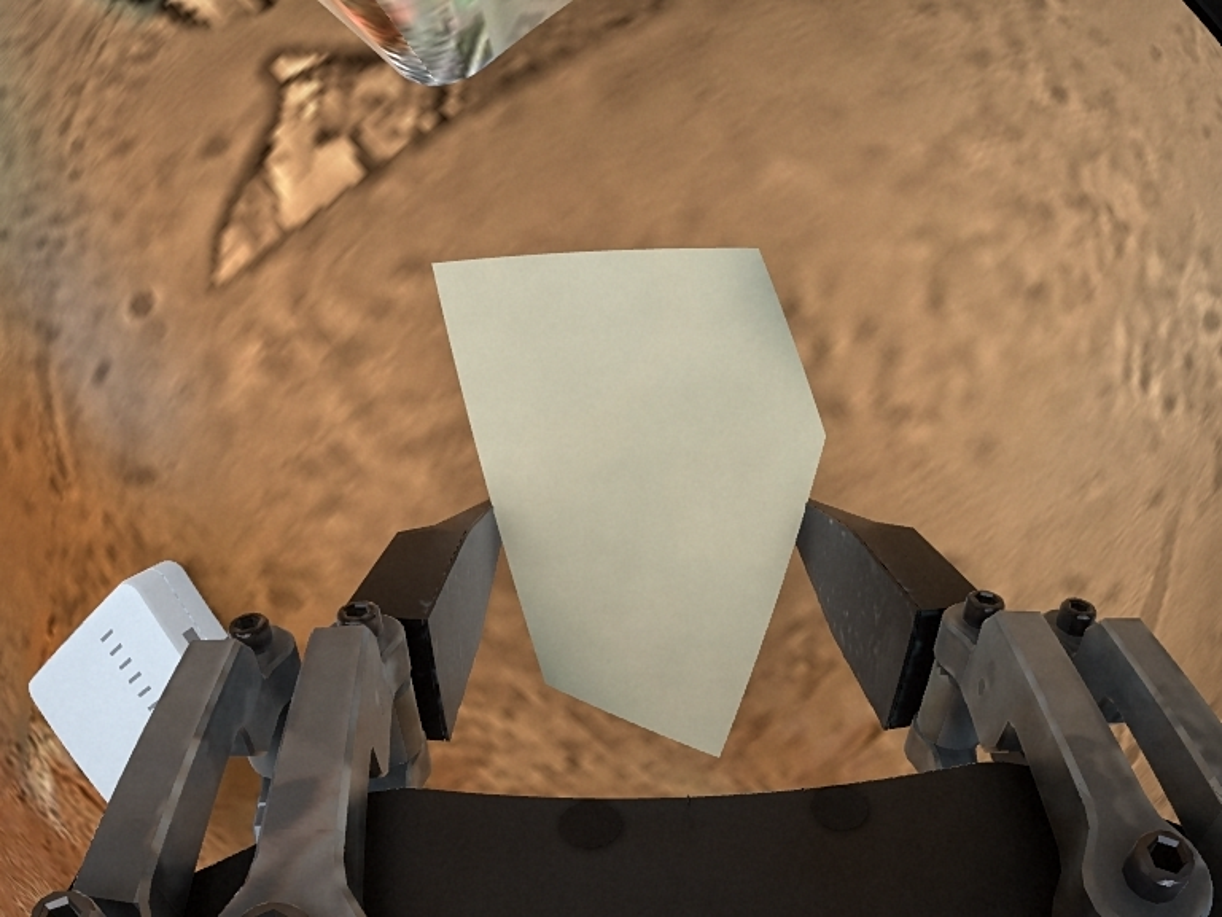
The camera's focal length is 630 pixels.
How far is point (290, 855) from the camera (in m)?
0.03
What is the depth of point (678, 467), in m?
0.12
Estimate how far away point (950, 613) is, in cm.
6.9
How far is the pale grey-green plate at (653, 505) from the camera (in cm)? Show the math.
Actual size ≈ 6.5 cm
Opposite edges: (498, 529), (822, 448)
Size in pixels = sqrt((822 - 498)^2 + (529 - 448)^2) = 334 px
Depth = focal length * actual size / size in pixels = 630 * 6.5 / 334 = 12.3 cm
